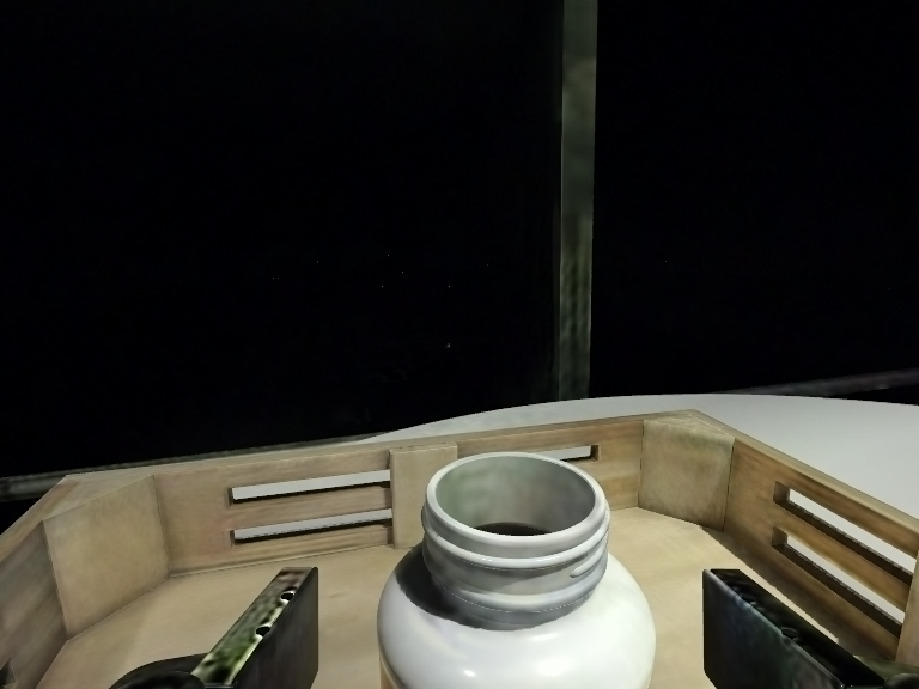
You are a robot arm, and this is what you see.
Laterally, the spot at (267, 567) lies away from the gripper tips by 0.10 m left.
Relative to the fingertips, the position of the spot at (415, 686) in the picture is lower.
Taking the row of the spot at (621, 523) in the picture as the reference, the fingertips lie below it.
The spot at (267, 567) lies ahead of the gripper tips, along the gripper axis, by 0.11 m.
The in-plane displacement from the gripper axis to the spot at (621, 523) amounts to 0.07 m right and 0.03 m down.
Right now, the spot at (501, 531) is 0.02 m from the gripper tips.
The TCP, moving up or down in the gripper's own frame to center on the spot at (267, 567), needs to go 0.04 m down.
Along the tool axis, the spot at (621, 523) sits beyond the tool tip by 0.14 m.
